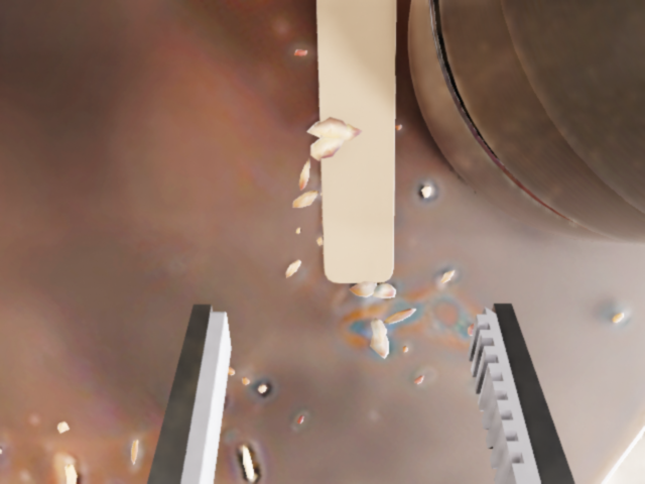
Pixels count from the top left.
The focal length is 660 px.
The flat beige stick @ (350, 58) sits 24.7 cm from the camera.
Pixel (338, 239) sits 24.8 cm from the camera.
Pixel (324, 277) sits 25.1 cm from the camera.
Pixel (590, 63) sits 11.7 cm from the camera.
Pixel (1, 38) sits 24.8 cm from the camera.
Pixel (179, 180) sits 25.0 cm from the camera.
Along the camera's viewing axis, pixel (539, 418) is 11.1 cm out.
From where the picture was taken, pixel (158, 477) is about 10.3 cm away.
